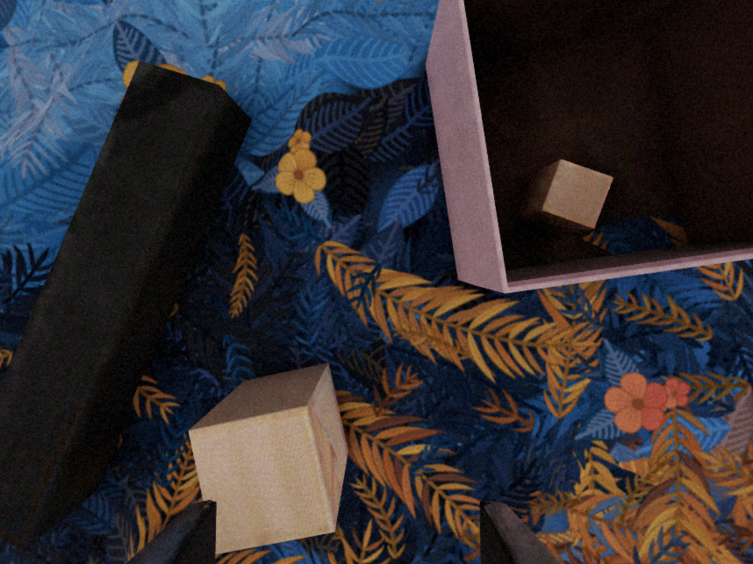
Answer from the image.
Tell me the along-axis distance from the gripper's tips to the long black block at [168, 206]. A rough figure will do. ~6 centimetres
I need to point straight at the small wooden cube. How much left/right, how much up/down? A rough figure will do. right by 10 centimetres; up by 12 centimetres
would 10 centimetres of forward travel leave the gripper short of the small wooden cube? no
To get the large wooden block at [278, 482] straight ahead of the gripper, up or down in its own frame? down
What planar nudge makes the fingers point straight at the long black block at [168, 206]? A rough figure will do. left by 10 centimetres; up by 11 centimetres
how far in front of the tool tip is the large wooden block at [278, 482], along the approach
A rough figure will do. ~4 centimetres
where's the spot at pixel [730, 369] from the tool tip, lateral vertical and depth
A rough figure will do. right by 23 centimetres; up by 2 centimetres; forward by 8 centimetres
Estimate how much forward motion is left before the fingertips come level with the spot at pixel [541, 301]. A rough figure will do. ~9 centimetres
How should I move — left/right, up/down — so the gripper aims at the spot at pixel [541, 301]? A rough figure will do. right by 12 centimetres; up by 6 centimetres
